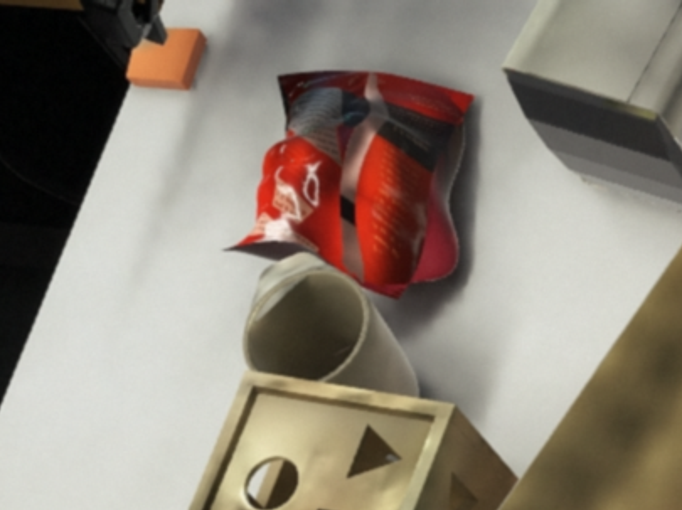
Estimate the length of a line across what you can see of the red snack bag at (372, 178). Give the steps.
Physical size ~ 11.4 cm
Edge pixels: (268, 149), (447, 200)
Size in pixels = sqrt((447 - 268)**2 + (200 - 149)**2) = 186 px
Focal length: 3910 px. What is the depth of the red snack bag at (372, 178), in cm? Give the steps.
Depth = focal length * physical size / size in pixels = 3910 * 11.4 / 186 = 239.6 cm
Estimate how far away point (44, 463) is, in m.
2.461
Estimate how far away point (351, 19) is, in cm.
252.0
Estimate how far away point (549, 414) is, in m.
2.321
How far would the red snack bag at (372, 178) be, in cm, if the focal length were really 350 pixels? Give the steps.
Depth = focal length * physical size / size in pixels = 350 * 11.4 / 186 = 21.5 cm
